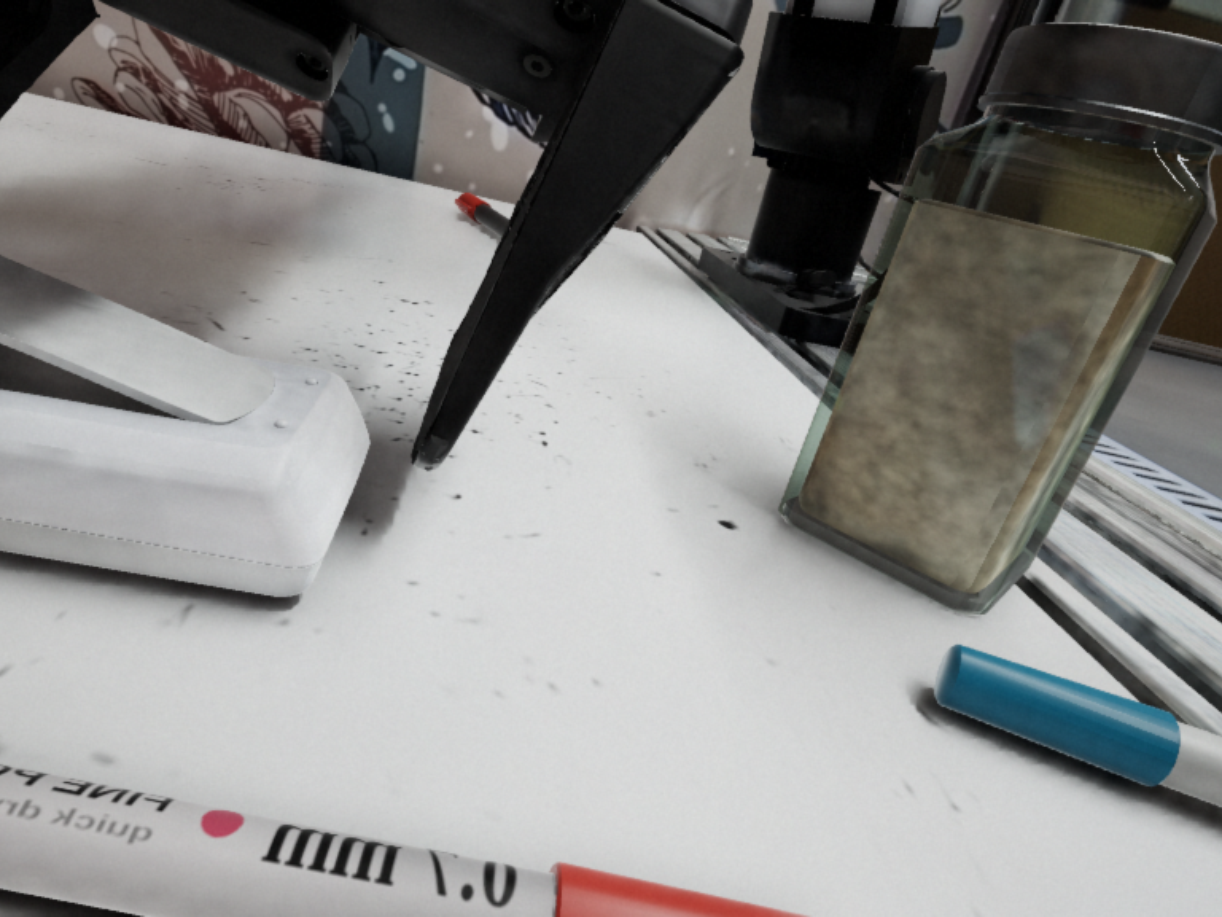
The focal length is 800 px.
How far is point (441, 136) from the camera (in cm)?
72.9
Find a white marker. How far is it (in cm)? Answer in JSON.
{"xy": [1214, 768], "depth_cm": 11.6}
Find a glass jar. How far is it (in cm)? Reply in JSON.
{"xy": [896, 454], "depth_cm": 16.7}
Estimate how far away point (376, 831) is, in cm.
8.7
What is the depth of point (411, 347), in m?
0.249
